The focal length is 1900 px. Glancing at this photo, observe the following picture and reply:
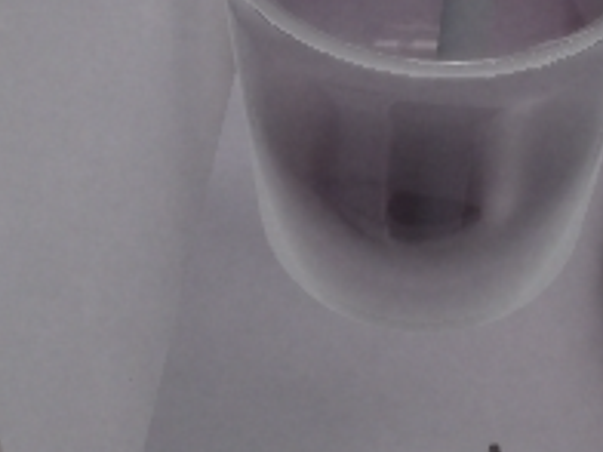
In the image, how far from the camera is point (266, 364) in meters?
0.447

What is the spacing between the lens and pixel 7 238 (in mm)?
290

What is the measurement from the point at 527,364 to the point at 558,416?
1.5 cm

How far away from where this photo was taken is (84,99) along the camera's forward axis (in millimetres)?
328

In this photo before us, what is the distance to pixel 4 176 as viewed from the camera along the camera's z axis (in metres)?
0.283

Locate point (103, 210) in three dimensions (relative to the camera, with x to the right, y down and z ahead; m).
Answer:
(-0.037, -0.003, 0.355)

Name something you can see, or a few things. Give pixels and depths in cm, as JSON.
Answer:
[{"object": "clear container", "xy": [496, 229], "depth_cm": 40.6}]

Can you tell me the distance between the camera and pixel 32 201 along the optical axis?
11.87 inches

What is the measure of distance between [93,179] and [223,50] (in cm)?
13.1

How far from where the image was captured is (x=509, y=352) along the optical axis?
17.64 inches

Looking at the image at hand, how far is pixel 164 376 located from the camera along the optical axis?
44.6 centimetres

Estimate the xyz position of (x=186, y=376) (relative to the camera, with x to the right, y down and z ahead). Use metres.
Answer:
(-0.027, 0.035, 0.446)

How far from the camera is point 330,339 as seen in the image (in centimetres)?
45.0
